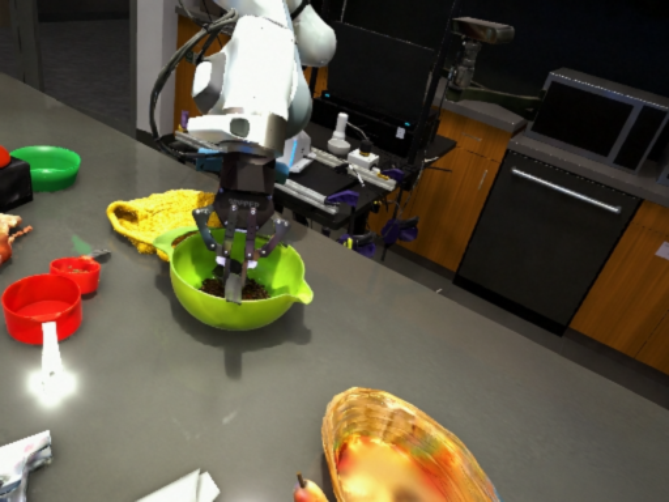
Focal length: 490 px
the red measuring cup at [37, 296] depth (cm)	66.4
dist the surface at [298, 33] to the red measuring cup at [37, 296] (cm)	79.9
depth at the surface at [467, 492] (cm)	53.3
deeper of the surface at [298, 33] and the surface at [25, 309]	surface at [298, 33]
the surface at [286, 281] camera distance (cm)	76.6
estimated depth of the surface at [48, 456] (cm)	49.1
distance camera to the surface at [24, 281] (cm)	64.0
